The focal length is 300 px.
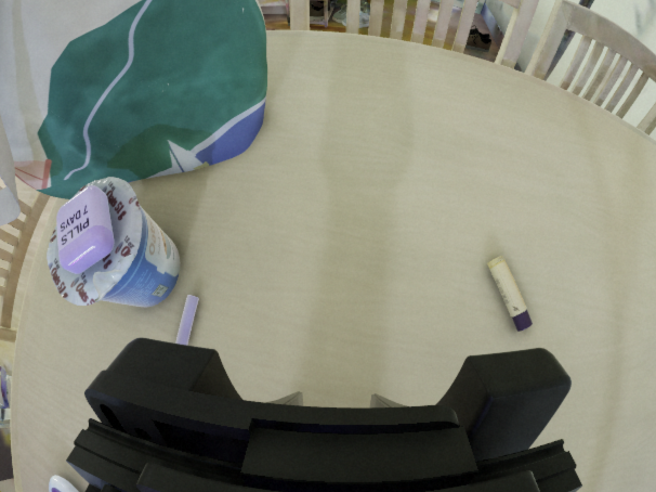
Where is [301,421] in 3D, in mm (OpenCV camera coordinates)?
(-3, 23, 35)

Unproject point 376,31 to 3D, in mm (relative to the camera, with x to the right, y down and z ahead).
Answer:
(98, -439, 505)

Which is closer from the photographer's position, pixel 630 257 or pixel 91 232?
pixel 91 232

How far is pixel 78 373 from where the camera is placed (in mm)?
209

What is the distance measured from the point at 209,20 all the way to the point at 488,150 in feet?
0.99

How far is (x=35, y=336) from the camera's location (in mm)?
218

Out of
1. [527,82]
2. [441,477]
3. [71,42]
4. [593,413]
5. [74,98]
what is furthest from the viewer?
[527,82]

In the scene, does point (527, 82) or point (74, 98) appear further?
point (527, 82)

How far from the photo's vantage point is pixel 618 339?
0.21 m

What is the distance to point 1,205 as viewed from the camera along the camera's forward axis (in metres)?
0.14

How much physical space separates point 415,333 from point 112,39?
0.32 metres

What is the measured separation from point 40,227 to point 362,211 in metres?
1.82

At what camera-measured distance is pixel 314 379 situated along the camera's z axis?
0.706 ft

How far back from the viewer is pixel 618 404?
0.19 metres

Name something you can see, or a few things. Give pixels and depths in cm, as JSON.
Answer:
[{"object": "small cream tube", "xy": [508, 288], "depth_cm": 22.2}, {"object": "thin pen", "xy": [191, 302], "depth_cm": 22.6}, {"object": "chair", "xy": [525, 7], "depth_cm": 34.7}]

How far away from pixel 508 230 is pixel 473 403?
0.863 feet

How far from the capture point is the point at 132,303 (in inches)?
8.14

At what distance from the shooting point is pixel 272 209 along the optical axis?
0.26 m
